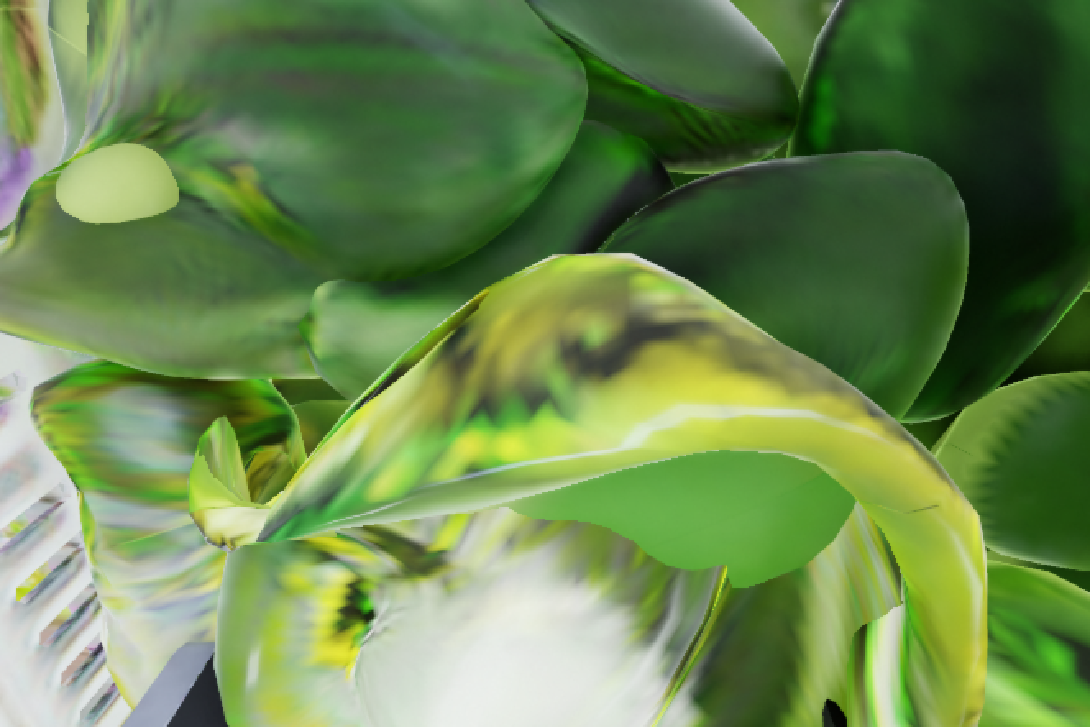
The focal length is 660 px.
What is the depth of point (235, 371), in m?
0.115
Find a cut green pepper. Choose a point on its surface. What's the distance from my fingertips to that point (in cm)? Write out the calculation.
Where the fingertips would meet: at (553, 666), depth ≈ 9.1 cm
Cut green pepper: at (688, 496), depth ≈ 6.1 cm
Ahead = object depth - fingertip depth = 6.1 - 9.1 = -3.0 cm
Right of the fingertips ≈ 1.4 cm
Down from the fingertips ≈ -2.8 cm
Distance = √(ahead² + right² + down²) = √((-3.0)² + 1.4² + (-2.8)²) = 4.3 cm
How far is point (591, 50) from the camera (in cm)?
9.8
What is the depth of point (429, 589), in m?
0.072
